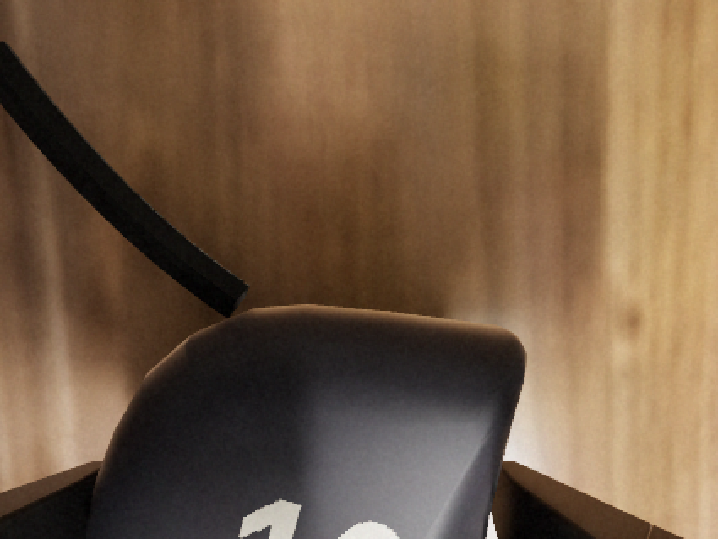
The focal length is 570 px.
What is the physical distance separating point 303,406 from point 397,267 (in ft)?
0.20

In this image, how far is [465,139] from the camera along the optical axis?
0.446ft

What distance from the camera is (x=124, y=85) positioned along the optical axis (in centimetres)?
13.5

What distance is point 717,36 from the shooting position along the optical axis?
0.446 feet

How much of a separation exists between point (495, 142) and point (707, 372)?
76 millimetres

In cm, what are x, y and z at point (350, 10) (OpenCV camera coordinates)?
(-0.2, -5.5, 13.5)

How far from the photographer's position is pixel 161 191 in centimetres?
13.6

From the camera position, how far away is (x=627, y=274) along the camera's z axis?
13.7 cm

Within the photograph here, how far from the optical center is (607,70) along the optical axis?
13.6cm

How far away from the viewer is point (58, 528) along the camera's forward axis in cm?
8.3

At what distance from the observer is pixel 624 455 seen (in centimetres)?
13.7

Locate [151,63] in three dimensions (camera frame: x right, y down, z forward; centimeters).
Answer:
(-4.7, -4.4, 13.5)

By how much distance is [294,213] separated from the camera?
0.14 m

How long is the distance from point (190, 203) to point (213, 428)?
0.226ft

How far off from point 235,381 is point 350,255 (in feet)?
0.20

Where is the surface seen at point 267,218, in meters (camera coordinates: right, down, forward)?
(-0.021, -0.010, 0.136)
